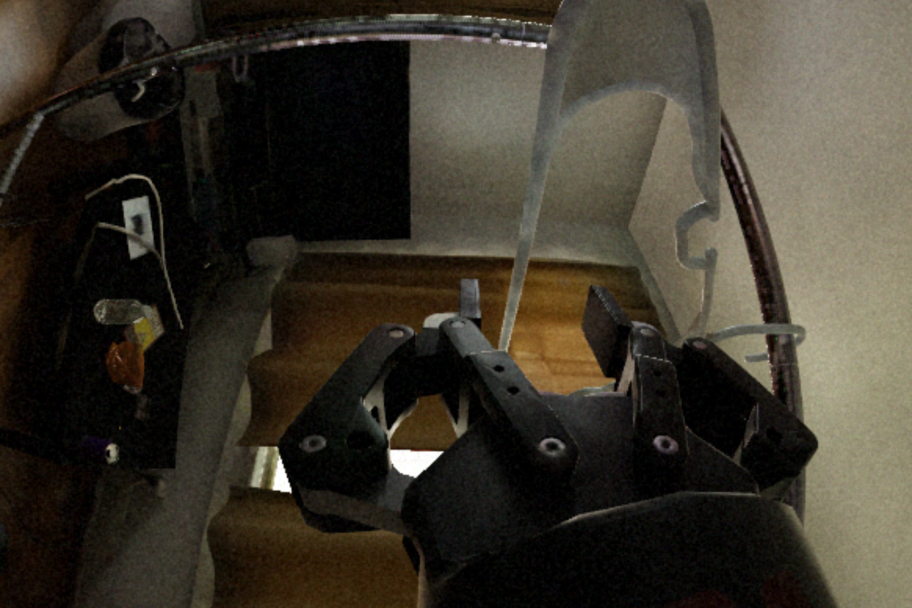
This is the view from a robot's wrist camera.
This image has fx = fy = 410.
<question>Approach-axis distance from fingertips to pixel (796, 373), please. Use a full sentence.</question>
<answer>The approach depth from the fingertips to pixel (796, 373) is about 2.8 centimetres.</answer>
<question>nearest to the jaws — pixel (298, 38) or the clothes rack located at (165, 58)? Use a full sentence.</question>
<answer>The fingertips lie closer to one of pixel (298, 38) and the clothes rack located at (165, 58): pixel (298, 38).</answer>
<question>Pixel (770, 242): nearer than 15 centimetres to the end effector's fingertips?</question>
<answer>Nope.</answer>
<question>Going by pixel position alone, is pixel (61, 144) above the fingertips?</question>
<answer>Yep.</answer>
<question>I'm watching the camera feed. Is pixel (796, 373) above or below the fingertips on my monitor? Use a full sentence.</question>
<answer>Pixel (796, 373) appears below the fingertips in the picture.</answer>
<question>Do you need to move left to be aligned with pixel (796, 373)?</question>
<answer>Nope.</answer>
